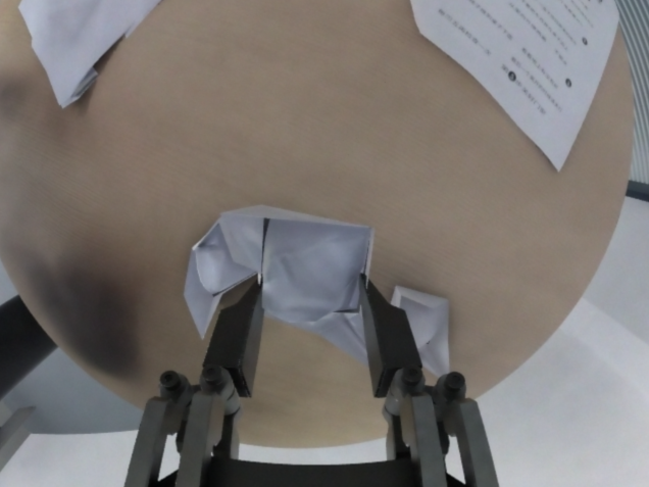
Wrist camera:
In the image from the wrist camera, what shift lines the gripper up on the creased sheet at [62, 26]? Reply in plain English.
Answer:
Aiming the tool tip at the creased sheet at [62, 26] without moving forward requires 0.237 m left and 0.173 m up.
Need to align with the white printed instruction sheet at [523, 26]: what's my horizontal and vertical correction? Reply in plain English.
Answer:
To point right at the white printed instruction sheet at [523, 26], I need to shift 0.182 m right and 0.156 m up.
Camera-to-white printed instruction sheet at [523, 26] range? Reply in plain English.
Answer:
Seen from the camera, the white printed instruction sheet at [523, 26] lies at a depth of 0.178 m.
